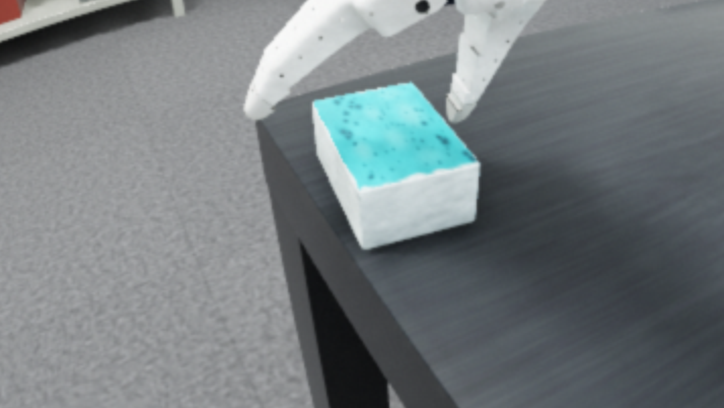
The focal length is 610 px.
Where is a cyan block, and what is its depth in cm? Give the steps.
Position in the image: (370, 145)
Edge pixels: (328, 178), (462, 143)
Apparent span = √((462 - 328)² + (178 - 143)²) = 138 px
Actual span ≈ 6.0 cm
Depth = focal length × actual span / apparent span = 610 × 6.0 / 138 = 26.5 cm
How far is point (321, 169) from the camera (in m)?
0.281
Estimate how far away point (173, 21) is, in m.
1.624
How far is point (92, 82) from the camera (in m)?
1.348
